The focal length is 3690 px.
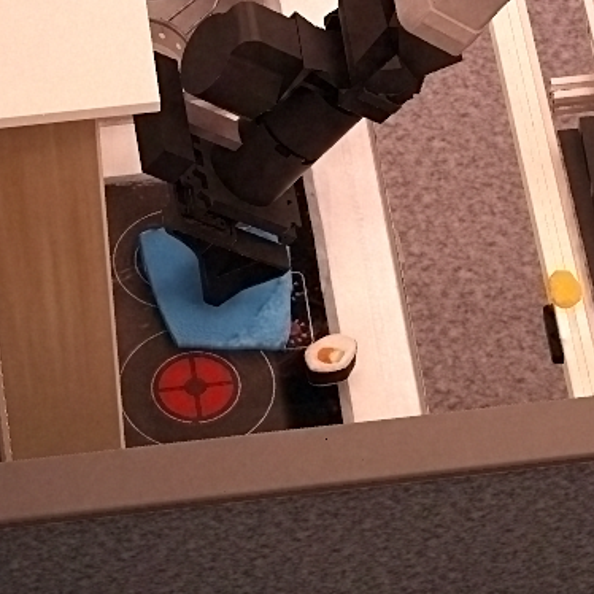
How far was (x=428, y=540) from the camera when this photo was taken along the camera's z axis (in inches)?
88.64

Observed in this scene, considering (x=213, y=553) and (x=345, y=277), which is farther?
(x=345, y=277)

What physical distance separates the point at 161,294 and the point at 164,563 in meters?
0.365

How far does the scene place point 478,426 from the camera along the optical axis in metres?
2.212

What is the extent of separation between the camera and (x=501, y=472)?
220.5 cm

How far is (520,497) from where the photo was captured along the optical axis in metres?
2.228

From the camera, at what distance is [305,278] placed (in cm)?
257.8

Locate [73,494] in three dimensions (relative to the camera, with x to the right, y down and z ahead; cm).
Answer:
(-13.2, 11.7, 218.4)

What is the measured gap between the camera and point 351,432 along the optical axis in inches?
87.00

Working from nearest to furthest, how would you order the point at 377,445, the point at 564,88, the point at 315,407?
the point at 377,445
the point at 315,407
the point at 564,88

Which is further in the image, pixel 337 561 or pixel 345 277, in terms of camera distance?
pixel 345 277

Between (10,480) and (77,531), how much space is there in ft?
0.164

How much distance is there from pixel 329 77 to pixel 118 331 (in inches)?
10.83

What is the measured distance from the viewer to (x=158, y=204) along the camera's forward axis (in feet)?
8.599

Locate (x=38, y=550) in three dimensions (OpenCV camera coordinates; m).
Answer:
(-0.154, 0.151, 2.205)

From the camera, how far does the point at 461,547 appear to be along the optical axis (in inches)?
89.04

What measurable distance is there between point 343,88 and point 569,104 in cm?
37.0

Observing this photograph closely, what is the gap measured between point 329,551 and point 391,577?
5.2 cm

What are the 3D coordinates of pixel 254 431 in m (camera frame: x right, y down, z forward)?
(-0.028, 0.091, 2.497)

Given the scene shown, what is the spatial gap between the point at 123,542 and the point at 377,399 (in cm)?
35.4

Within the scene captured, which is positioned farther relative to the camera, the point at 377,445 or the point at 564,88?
the point at 564,88

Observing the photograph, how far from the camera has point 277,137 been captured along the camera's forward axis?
2.429 m

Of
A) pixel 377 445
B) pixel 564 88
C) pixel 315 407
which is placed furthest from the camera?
pixel 564 88
